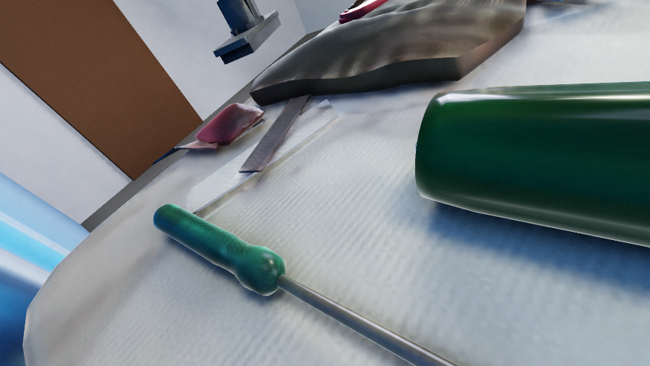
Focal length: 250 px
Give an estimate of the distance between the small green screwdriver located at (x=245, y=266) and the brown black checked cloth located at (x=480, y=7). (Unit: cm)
13.4
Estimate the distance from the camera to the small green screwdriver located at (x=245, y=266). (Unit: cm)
5.2
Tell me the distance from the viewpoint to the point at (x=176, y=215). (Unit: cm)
7.3
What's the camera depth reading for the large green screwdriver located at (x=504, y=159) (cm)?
3.9
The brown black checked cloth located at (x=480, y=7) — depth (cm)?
10.8
